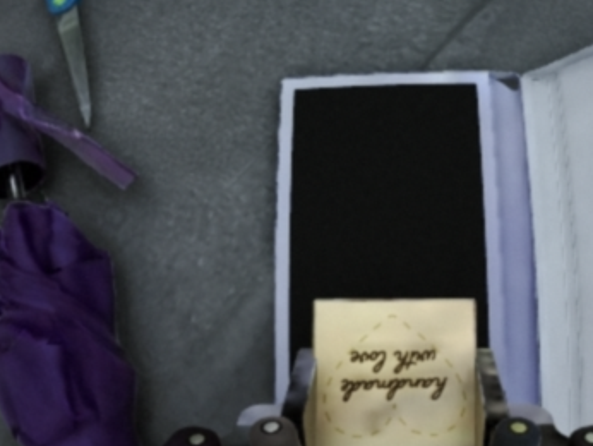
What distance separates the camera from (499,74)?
280mm

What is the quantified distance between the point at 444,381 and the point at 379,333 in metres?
0.024

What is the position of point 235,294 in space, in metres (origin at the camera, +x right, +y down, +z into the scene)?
(-0.029, 0.033, 0.282)

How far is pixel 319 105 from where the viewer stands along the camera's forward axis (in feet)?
0.944

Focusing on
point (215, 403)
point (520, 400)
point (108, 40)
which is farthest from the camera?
point (108, 40)

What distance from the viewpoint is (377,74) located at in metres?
0.288

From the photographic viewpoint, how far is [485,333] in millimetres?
247

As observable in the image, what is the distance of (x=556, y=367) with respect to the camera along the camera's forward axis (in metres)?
0.243

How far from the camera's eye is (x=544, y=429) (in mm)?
140

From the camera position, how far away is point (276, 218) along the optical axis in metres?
0.282

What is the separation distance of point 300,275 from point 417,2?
0.514 ft

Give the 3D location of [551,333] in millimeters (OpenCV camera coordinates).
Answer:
(112, 48, 247)

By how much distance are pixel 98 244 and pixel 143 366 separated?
0.220 feet

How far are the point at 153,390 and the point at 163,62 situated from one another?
17.2 centimetres

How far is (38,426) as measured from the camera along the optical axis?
229 millimetres

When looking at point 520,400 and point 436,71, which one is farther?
point 436,71

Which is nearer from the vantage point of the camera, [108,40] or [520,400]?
[520,400]

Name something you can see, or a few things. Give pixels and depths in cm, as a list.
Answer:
- small tan wooden block (415,376): 17.3 cm
